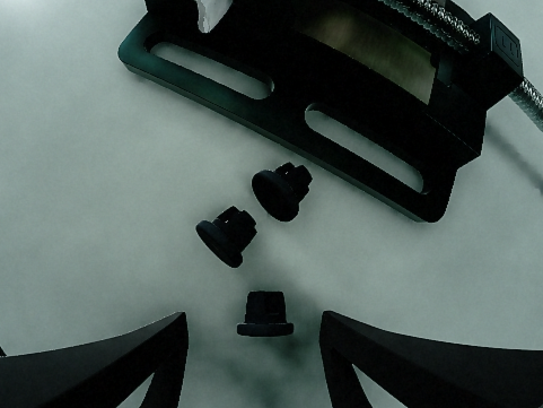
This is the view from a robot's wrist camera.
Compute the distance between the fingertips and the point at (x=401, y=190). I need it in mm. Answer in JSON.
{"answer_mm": 72}
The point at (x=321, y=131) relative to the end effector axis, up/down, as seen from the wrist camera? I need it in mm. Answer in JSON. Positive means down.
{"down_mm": -68}
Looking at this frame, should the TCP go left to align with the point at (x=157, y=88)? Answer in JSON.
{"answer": true}
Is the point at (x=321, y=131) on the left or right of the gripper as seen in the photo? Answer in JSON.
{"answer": "right"}
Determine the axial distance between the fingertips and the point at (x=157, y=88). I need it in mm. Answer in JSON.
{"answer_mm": 28}
